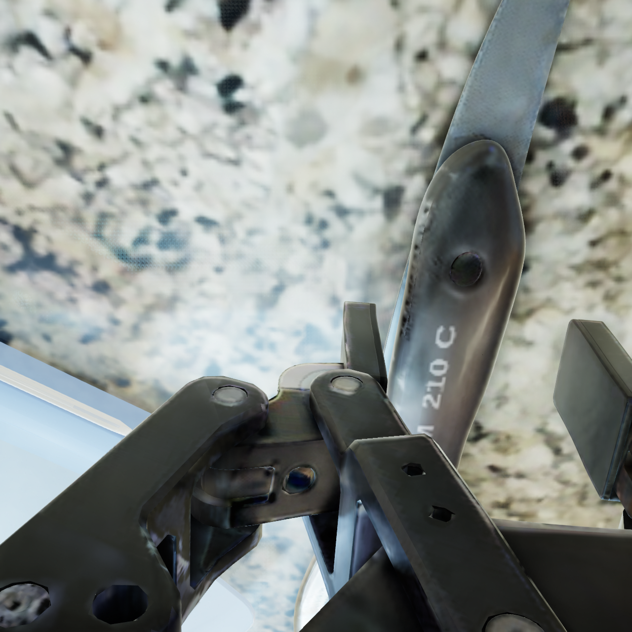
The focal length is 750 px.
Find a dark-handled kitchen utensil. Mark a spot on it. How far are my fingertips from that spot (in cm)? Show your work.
Where the fingertips would meet: pixel (465, 348), depth ≈ 16.9 cm
Dark-handled kitchen utensil: pixel (453, 291), depth ≈ 15.3 cm
Forward = object depth - fingertip depth = 15.3 - 16.9 = -1.6 cm
Right of the fingertips ≈ -0.6 cm
Down from the fingertips ≈ -1.2 cm
Distance = sqrt(forward^2 + right^2 + down^2) = sqrt((-1.6)^2 + (-0.6)^2 + (-1.2)^2) = 2.1 cm
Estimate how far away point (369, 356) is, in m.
0.136
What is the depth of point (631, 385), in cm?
13.3
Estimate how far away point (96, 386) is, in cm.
19.7
